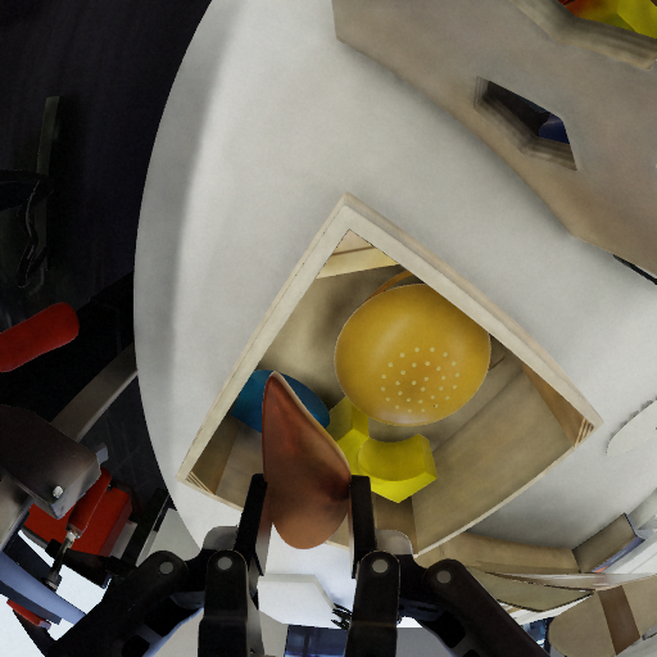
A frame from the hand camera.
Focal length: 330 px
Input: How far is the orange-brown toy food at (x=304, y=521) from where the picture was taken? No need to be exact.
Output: 5 inches
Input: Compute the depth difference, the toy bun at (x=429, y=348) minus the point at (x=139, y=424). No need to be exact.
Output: -45 inches
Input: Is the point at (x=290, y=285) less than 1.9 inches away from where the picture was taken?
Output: no
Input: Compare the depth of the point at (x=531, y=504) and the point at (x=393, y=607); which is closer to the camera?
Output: the point at (x=393, y=607)
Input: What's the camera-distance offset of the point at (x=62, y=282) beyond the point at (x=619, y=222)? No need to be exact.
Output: 36 inches
